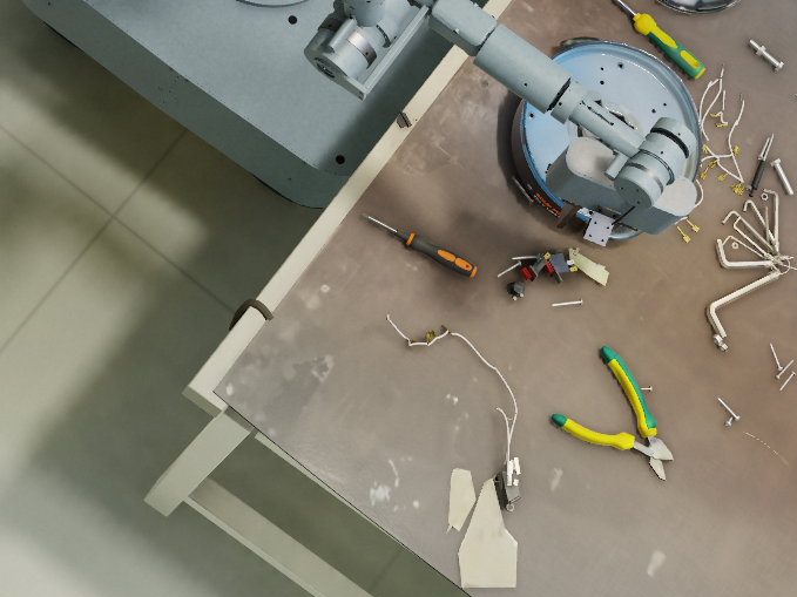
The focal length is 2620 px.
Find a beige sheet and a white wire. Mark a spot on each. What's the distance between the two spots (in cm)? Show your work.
Beige sheet: at (498, 548), depth ≈ 312.7 cm
White wire: at (508, 476), depth ≈ 313.2 cm
Gap across the image ≈ 8.6 cm
Depth gap = 313.2 - 312.7 = 0.5 cm
Straight-line distance = √(gap across the image² + depth gap²) = √(8.6² + 0.5²) = 8.6 cm
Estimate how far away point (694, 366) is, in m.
3.27
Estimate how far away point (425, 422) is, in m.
3.14
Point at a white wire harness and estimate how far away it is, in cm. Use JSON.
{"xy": [736, 190], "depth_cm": 335.2}
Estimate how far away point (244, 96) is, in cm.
342.3
